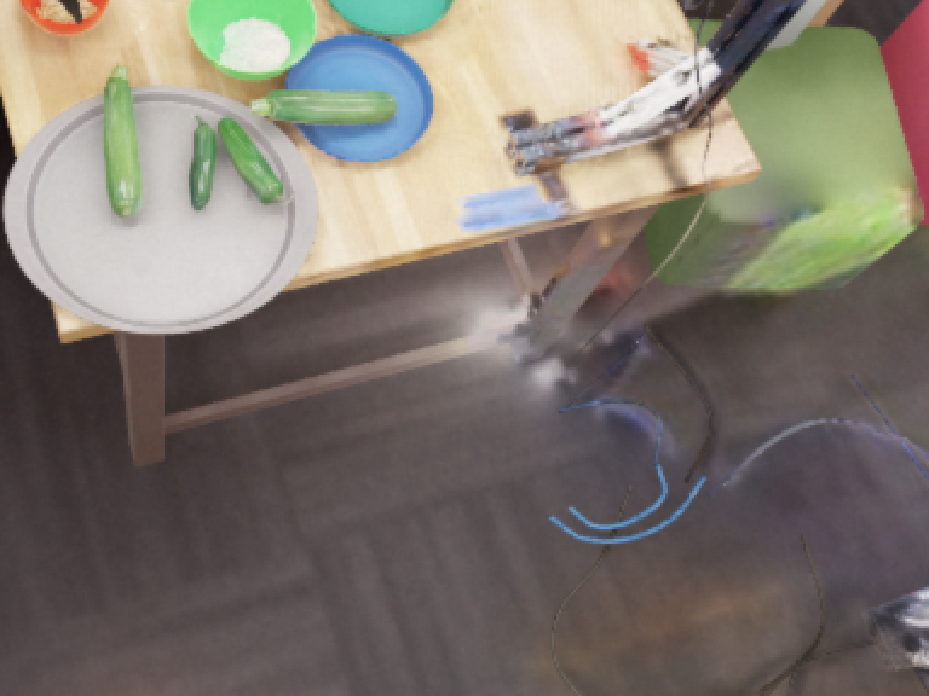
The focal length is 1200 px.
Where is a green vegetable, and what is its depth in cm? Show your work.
Position in the image: (339, 102)
Endpoints: (251, 107), (396, 107)
Apparent span = 396 − 251 = 145 px
True span ≈ 17.9 cm
Depth = focal length × true span ÷ apparent span = 1200 × 17.9 ÷ 145 = 148.1 cm
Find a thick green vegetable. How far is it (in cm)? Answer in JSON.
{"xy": [245, 165], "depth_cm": 140.2}
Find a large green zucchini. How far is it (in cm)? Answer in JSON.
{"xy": [124, 196], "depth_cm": 135.3}
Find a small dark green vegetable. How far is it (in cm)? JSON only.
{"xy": [204, 143], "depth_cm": 140.7}
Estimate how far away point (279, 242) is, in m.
1.401
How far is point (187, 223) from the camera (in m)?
1.394
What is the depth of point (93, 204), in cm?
138.6
